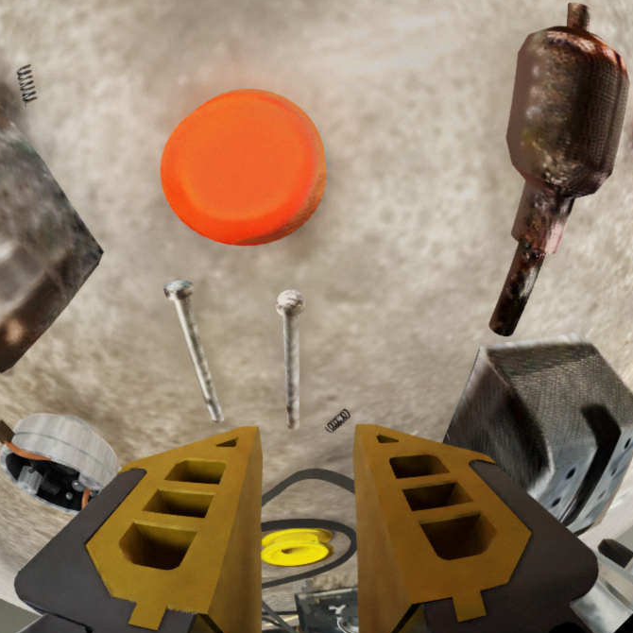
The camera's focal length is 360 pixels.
Give me the depth of the motor end cap at (47, 443).
Options: 17.0 cm | 10.2 cm | 28.3 cm
10.2 cm

what is distance of the motor armature at (581, 123) to the camera
Options: 6.4 cm | 10.9 cm
6.4 cm

Which one's nearer, the spot at pixel (227, 435) or the dark grey cable at (326, 474)?
Options: the dark grey cable at (326, 474) | the spot at pixel (227, 435)
the spot at pixel (227, 435)

Measure how far the orange bottle cap at (217, 190) and the dark grey cable at (326, 474) are from each other.
Options: 12.9 cm | 25.2 cm
12.9 cm

i need the depth for the spot at pixel (26, 462)
Options: 7.9 cm | 17.9 cm | 11.9 cm
11.9 cm

